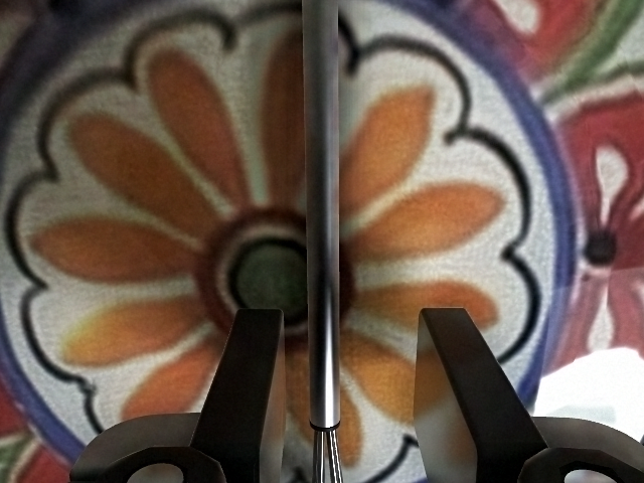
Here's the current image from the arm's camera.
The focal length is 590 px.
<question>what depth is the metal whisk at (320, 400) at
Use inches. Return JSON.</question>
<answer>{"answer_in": 3.8}</answer>
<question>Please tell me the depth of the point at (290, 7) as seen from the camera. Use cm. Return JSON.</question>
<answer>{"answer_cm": 8.8}</answer>
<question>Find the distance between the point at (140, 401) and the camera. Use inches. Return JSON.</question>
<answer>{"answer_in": 4.3}</answer>
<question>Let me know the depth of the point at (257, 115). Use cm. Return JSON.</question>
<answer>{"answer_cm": 9.3}</answer>
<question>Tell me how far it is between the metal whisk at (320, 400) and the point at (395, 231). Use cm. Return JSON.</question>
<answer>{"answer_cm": 3.0}</answer>
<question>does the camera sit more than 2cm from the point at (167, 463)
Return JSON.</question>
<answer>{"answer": true}</answer>
